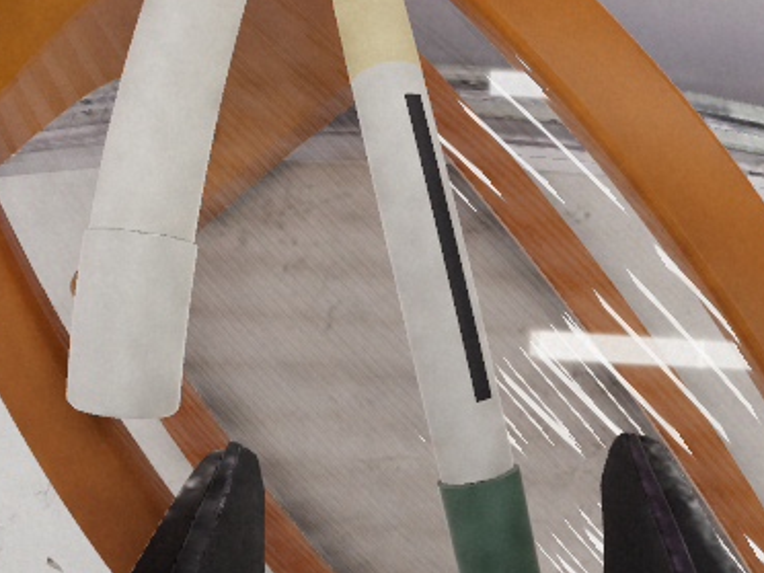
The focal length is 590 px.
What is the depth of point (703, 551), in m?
0.060
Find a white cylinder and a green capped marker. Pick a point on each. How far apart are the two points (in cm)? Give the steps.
White cylinder: at (155, 130), depth ≈ 8.3 cm
Green capped marker: at (477, 407), depth ≈ 8.8 cm
Difference in the image plane ≈ 6.8 cm
Depth difference = 8.8 − 8.3 = 0.5 cm
Straight-line distance = √(difference in the image plane² + depth difference²) = √(6.8² + 0.5²) = 6.8 cm
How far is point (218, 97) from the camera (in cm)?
9.3
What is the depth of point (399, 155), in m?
0.087
